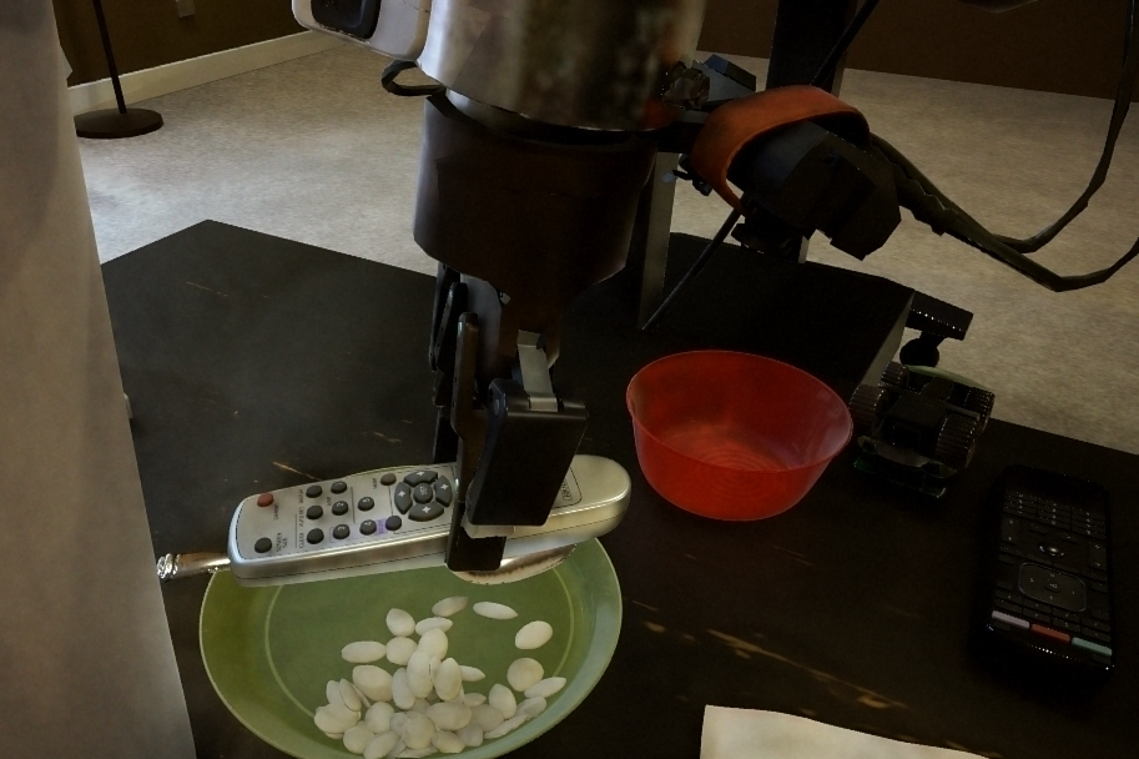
the red bowl near (x=749, y=411) width across - 11.4cm
the red bowl near (x=749, y=411) distance to camera - 53.2cm
lens-to-silver remote controller near (x=417, y=519) distance - 34.9cm
depth to the pumpkin seed near (x=417, y=685) - 36.4cm
